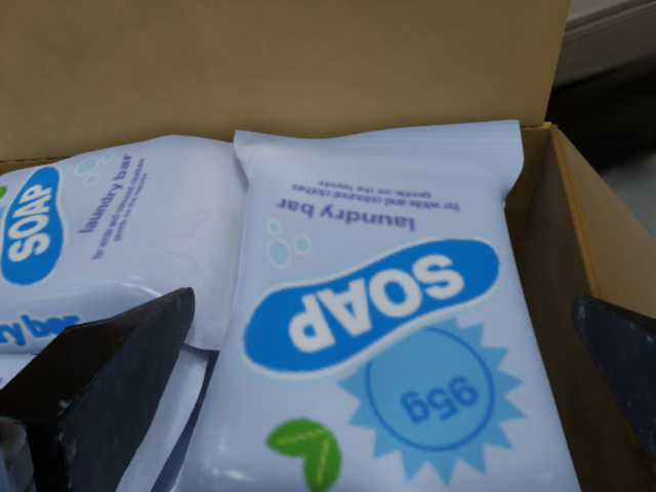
In this image, the spot at <122, 242> sits on the gripper's left.
The gripper, to aim squarely at the spot at <90, 106>, must move in the image up.
Compared with the fingertips, the spot at <94, 199> sits off to the side by 85 millimetres left.
To reach the spot at <90, 106>, the hand has to go left.
